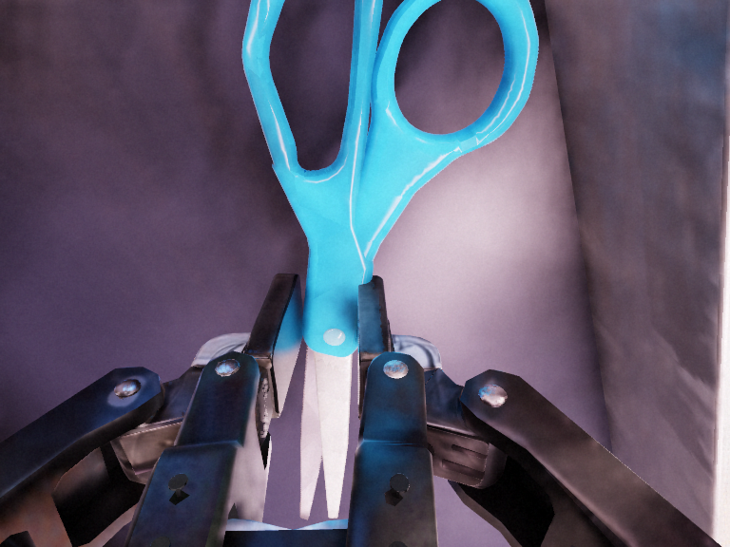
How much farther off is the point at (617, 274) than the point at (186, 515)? About 8.3 centimetres
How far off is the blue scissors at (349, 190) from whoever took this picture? About 10.5 centimetres
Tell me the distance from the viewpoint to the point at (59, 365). About 18.8 centimetres
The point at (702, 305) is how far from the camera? About 9.8 centimetres
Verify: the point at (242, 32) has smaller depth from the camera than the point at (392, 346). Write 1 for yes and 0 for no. 0
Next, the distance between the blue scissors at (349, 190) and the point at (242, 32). About 6.5 centimetres
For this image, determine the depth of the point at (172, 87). About 13.4 centimetres
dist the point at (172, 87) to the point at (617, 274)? About 15.7 centimetres
